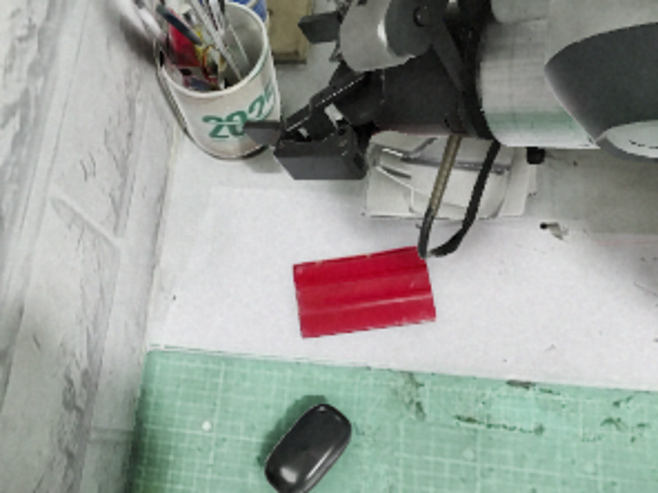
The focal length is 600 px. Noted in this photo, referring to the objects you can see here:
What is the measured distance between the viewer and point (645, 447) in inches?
17.29

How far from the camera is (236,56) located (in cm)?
48.4

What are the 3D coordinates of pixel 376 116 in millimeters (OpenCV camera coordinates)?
(23, -76, 375)

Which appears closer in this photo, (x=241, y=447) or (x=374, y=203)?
(x=241, y=447)

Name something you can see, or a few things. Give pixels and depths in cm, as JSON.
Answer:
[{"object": "black rounded gadget", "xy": [290, 460], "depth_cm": 40.8}, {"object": "red ridged rectangle", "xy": [401, 292], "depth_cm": 47.6}]

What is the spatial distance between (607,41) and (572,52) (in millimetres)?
13

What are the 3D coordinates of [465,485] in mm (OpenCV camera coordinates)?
(90, 168, 430)

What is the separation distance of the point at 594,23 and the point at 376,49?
0.336ft

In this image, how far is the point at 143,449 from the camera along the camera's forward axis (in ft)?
1.44

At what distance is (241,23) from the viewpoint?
1.563ft

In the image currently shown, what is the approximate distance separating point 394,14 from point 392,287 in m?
0.24

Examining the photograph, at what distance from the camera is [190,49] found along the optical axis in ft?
1.50

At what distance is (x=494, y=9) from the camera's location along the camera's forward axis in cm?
31.0

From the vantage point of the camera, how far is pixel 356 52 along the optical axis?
0.29 meters

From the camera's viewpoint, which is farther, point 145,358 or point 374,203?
point 374,203

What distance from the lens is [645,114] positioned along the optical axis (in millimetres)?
206

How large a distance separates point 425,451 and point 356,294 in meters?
0.13
